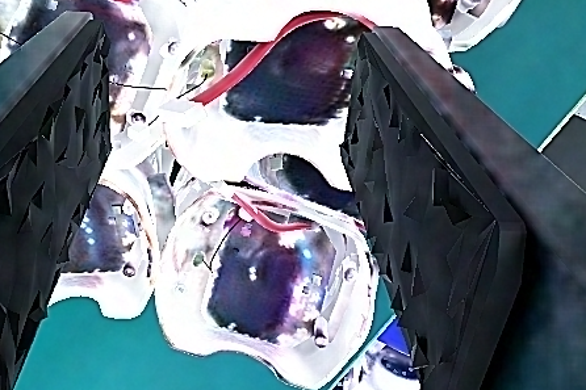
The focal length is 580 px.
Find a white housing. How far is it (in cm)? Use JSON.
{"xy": [230, 239], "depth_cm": 25.1}
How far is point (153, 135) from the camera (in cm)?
21.3
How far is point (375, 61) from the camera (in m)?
0.077
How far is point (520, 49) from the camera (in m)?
0.297
